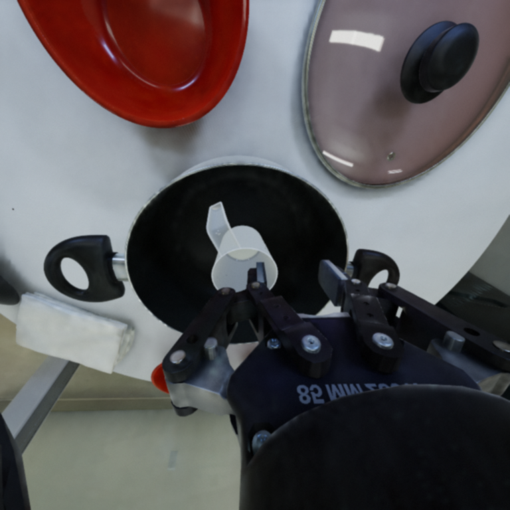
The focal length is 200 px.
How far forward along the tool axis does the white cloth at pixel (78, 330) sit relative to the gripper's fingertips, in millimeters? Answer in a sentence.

Only counting the approach direction, the white cloth at pixel (78, 330) is forward of the fingertip plane by 130 millimeters.

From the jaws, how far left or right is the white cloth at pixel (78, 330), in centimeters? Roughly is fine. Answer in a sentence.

To be in line with the white cloth at pixel (78, 330), the fingertips should slide 34 centimeters to the left.

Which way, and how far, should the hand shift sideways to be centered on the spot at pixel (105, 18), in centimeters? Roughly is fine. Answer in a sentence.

In the left-right direction, the spot at pixel (105, 18) is displaced from the claw by 17 centimeters to the left.

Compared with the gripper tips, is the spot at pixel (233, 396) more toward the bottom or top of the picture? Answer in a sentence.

The spot at pixel (233, 396) is nearer the bottom of the picture than the gripper tips.

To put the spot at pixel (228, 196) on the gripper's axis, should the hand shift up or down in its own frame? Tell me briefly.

The gripper should go up.

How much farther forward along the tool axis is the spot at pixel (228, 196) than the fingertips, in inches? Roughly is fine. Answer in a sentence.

Counting only the direction the gripper points, the spot at pixel (228, 196) is ahead of the jaw tips by 5 inches.

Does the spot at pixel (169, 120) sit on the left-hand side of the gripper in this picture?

Yep

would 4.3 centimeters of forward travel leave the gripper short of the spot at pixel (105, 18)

Yep

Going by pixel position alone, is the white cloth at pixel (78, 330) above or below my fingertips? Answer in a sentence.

The white cloth at pixel (78, 330) appears below the fingertips in the photo.

